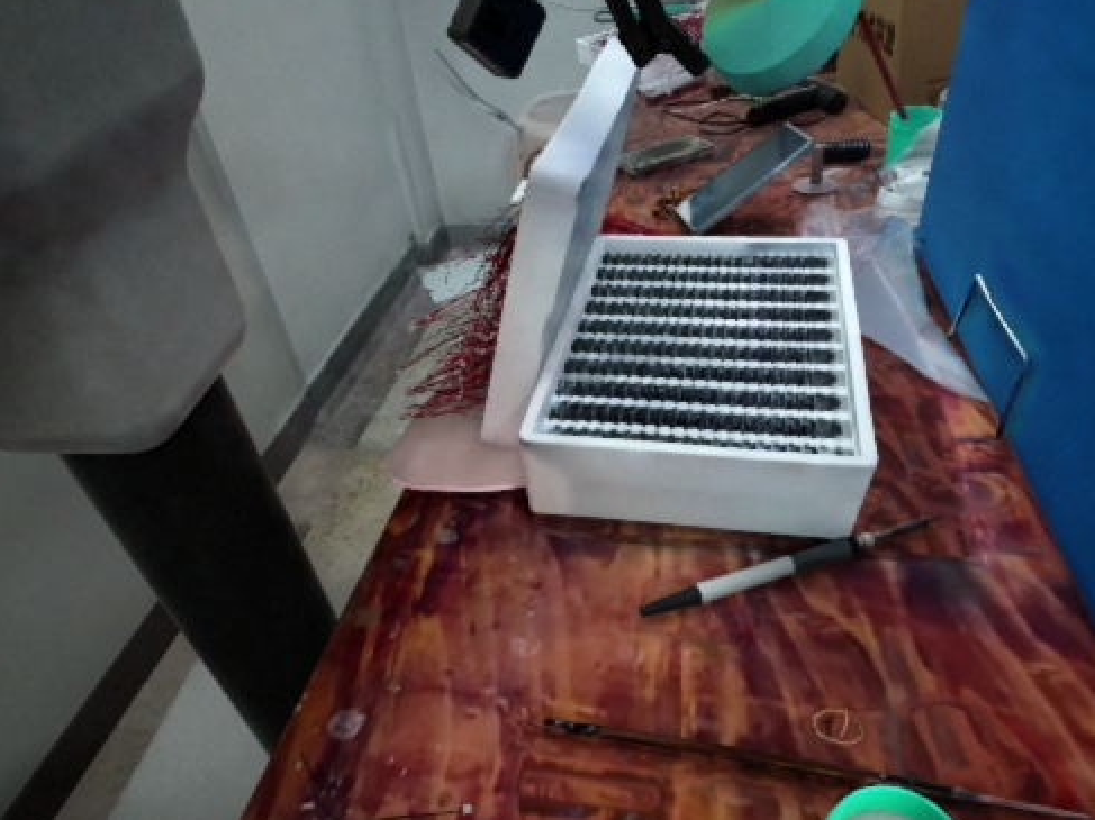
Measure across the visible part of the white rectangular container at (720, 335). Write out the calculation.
True span ≈ 24.9 cm
Edge pixels: (537, 383), (867, 389)
Apparent span = √((867 − 537)² + (389 − 383)²) = 330 px
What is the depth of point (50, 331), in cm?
45.3
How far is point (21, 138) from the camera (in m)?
0.38
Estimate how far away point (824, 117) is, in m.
1.24
